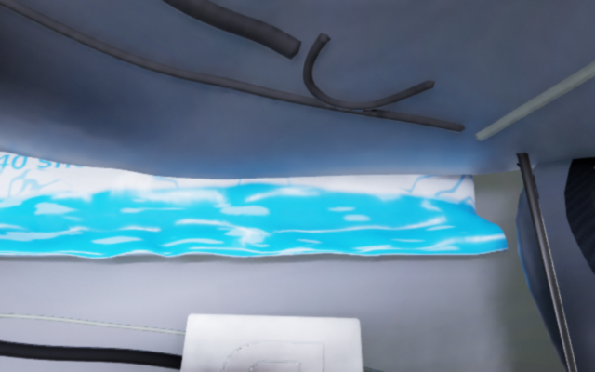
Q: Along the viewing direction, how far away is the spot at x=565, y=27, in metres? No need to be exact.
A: 0.10 m.
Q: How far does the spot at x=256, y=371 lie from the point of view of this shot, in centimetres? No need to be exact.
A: 15 cm.
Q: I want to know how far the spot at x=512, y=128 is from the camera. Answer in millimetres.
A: 144 mm.
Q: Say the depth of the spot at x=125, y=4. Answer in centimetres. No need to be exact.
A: 12 cm.
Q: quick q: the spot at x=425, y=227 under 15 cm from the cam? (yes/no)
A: No.
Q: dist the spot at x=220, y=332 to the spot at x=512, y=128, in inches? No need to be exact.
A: 4 in.
